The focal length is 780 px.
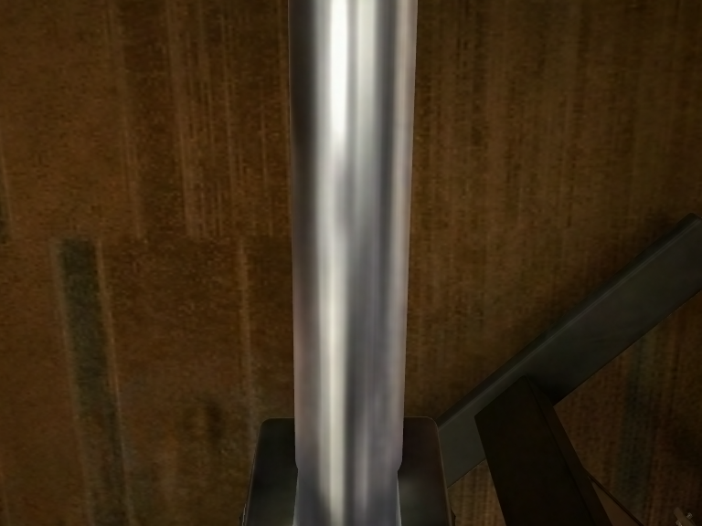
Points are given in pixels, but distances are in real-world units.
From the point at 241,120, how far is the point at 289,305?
0.237m

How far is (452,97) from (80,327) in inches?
21.53

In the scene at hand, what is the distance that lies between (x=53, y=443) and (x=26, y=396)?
0.076 metres

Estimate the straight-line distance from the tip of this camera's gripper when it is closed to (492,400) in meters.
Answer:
0.827

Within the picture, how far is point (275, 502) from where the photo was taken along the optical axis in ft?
0.351

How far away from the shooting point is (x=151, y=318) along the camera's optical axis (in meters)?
0.999

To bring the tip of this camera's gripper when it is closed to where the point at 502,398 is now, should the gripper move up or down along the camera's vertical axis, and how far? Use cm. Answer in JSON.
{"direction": "down", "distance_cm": 12.2}

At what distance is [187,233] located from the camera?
3.157ft

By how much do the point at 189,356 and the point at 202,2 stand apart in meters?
0.438

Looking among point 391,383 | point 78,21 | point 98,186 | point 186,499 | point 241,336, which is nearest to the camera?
point 391,383

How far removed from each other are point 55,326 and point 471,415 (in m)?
0.535

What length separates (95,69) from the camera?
901 mm

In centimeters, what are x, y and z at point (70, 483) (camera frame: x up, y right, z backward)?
(-30.3, -38.5, -107.8)

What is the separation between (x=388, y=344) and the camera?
104 mm

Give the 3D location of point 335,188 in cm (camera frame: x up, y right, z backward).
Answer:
(0.9, -0.2, -9.5)

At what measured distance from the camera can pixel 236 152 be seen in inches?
36.61

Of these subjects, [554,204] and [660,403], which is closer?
[554,204]

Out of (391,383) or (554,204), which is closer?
(391,383)

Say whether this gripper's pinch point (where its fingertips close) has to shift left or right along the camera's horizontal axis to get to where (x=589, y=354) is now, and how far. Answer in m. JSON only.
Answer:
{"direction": "right", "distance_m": 0.277}

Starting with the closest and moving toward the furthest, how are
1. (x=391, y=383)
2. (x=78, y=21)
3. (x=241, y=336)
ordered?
(x=391, y=383), (x=78, y=21), (x=241, y=336)

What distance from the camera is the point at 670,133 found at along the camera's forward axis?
91.8cm

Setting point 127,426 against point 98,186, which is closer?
point 98,186

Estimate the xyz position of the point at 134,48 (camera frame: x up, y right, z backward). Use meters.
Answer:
(0.244, -0.246, -0.893)

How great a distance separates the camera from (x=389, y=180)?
96 mm

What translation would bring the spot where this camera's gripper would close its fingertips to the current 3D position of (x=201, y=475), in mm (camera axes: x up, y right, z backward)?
(-256, -204, -941)

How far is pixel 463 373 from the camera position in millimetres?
1019
